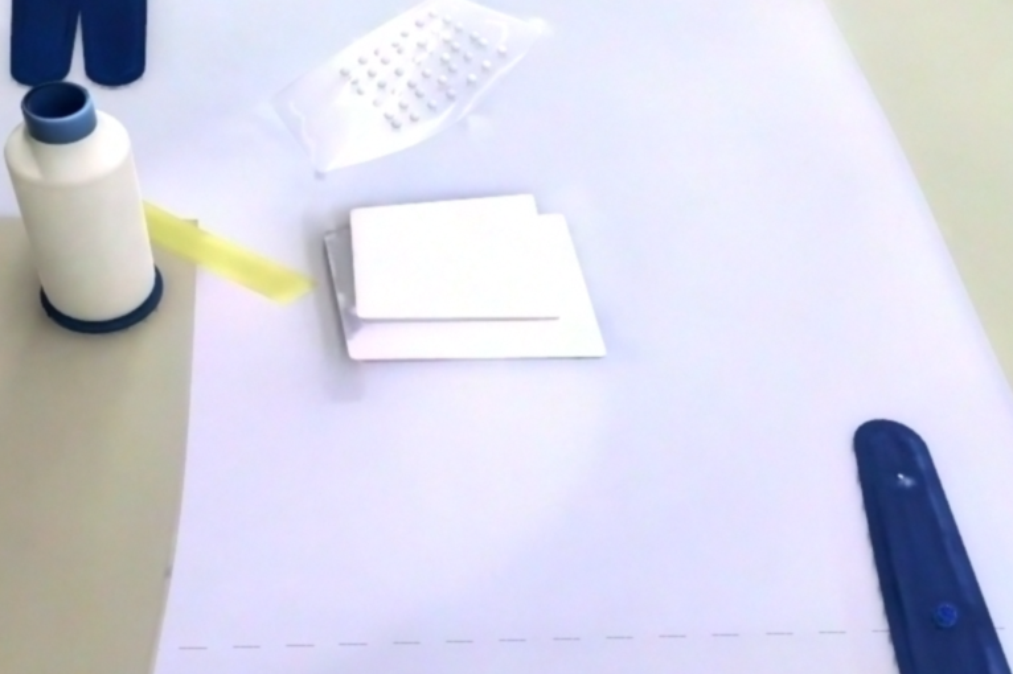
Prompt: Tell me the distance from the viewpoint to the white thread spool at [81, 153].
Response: It's about 18.8 in away.

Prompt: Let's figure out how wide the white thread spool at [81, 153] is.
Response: Close to 2.0 in.

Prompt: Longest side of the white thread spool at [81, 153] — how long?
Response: Roughly 4.6 in.

